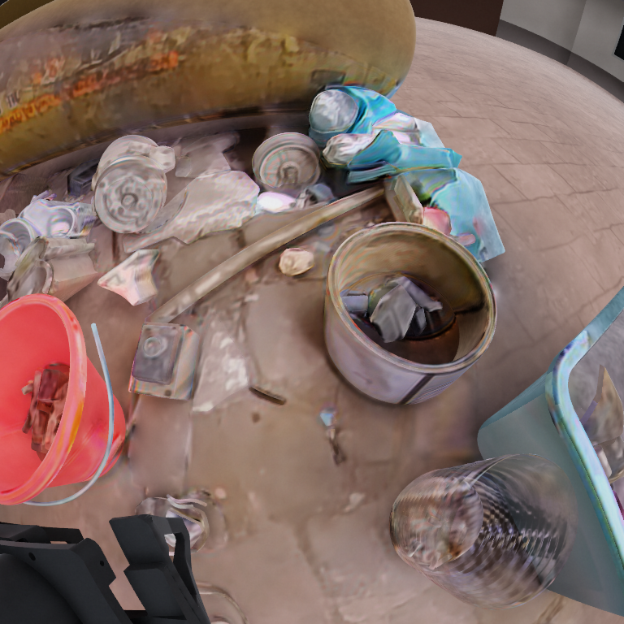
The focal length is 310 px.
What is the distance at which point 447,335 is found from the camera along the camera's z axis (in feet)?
0.983

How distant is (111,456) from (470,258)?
39.5cm

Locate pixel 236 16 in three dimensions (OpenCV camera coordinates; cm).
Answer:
(-9.0, -35.4, 24.7)

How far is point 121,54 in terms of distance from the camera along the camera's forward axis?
24.0cm

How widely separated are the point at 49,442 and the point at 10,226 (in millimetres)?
314

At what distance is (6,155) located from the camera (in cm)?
28.1

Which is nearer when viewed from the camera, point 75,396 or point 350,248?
point 75,396

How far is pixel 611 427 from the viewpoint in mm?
118

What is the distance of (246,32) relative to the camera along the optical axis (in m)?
0.264

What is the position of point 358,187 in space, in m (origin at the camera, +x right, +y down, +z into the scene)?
(0.069, -0.185, 0.434)

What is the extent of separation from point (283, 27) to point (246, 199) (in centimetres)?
25.3

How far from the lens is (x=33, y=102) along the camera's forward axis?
0.234 m

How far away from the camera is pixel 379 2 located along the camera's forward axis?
25.6 centimetres

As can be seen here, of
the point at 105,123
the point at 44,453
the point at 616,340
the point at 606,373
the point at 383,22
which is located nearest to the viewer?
the point at 606,373

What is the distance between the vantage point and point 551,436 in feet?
0.497

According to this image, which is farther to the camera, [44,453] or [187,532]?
[44,453]

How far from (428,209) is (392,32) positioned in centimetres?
25.6

